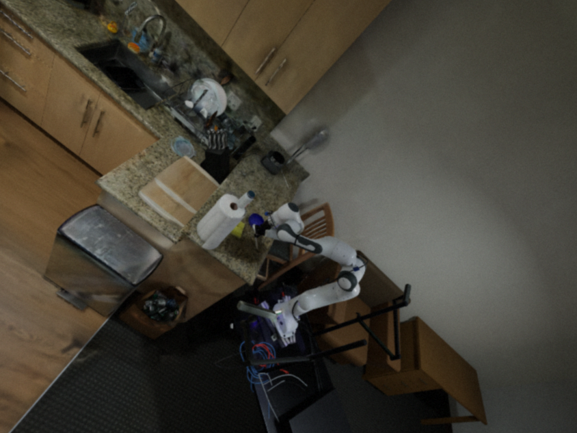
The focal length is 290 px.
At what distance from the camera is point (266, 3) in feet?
5.372

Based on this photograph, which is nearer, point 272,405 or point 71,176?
point 272,405

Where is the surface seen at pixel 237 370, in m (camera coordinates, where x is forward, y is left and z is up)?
(2.347, 0.405, -1.254)

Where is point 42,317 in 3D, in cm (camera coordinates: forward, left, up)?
(177.3, 146.0, -60.4)

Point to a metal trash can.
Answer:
(79, 255)

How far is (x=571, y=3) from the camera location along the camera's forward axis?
1358mm

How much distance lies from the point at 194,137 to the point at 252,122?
0.498 m

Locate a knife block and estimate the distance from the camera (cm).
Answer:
(219, 165), 196.6 cm

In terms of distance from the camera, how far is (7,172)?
2051mm

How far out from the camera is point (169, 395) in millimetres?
1966

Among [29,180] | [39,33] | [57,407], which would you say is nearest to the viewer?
[57,407]

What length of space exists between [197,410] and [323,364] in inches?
36.81

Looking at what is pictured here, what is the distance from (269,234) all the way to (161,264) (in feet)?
2.565

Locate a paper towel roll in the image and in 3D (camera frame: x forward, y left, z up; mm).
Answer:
[223, 224], at (1488, 319, -45)

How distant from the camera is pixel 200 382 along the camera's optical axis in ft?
6.985

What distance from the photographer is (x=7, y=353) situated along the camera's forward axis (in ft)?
5.260

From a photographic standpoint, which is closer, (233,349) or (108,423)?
(108,423)

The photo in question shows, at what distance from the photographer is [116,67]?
215.0 cm

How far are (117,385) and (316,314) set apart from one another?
1500 millimetres

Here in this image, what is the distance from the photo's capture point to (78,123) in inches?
83.79
